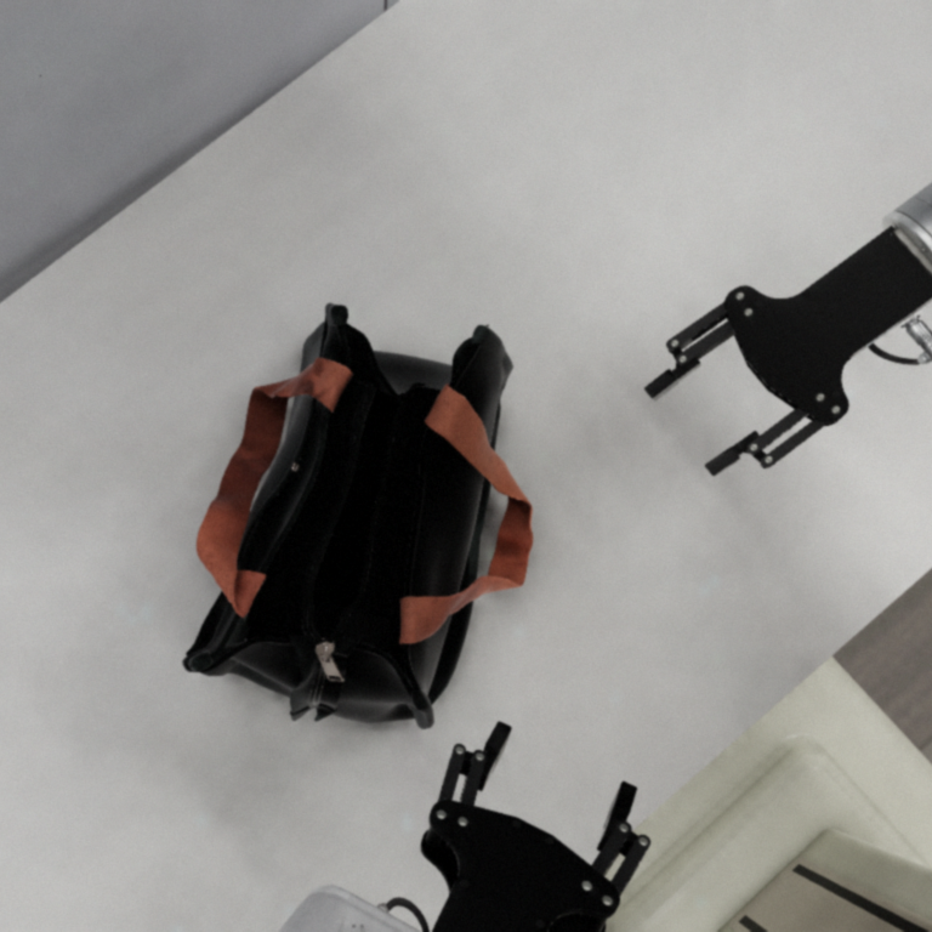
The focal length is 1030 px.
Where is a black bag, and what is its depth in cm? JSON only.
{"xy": [390, 458], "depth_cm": 57.6}
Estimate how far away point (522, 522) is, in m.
0.687
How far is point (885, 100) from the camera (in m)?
0.803
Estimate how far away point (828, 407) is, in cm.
55.4
